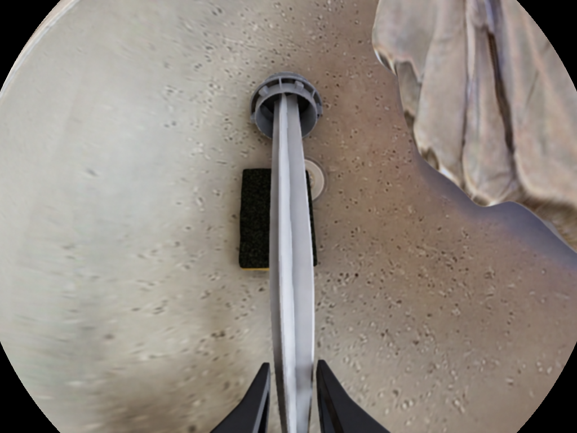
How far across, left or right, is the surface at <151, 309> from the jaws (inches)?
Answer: Left 5 inches
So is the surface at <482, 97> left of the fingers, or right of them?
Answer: Right
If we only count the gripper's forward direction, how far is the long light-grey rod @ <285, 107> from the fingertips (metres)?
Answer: Approximately 0.16 metres
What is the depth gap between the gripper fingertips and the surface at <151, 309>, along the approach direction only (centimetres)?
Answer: Approximately 5 centimetres
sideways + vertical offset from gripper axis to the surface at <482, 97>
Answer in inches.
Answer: Right 4 inches, up 6 inches
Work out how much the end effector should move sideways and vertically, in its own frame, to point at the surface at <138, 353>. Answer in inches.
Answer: Left 4 inches, down 1 inch
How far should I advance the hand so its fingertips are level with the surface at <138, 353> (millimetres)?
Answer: Approximately 8 millimetres
